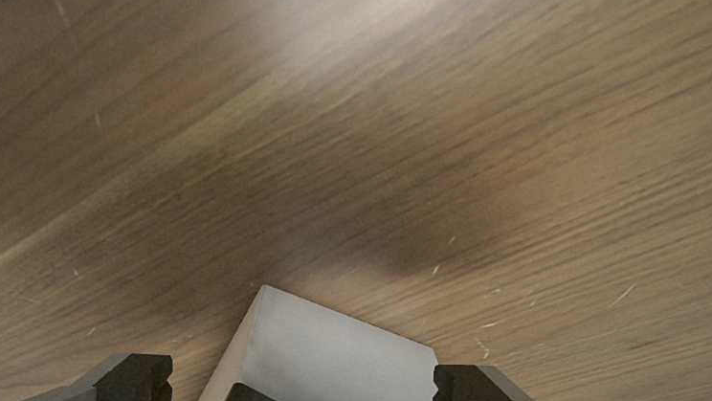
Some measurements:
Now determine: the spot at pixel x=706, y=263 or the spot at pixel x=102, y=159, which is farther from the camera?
I think the spot at pixel x=706, y=263.
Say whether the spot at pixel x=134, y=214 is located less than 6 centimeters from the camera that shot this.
no
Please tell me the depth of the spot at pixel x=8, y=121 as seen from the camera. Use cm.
Somewhere near 9.5 centimeters.
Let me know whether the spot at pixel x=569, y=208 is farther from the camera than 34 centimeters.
no
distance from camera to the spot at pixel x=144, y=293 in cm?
The depth is 14.1 centimeters.
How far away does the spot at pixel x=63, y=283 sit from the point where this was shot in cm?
Maybe 13.2 centimeters.
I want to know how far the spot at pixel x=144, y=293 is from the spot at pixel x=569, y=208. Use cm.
roughly 21.1 centimeters
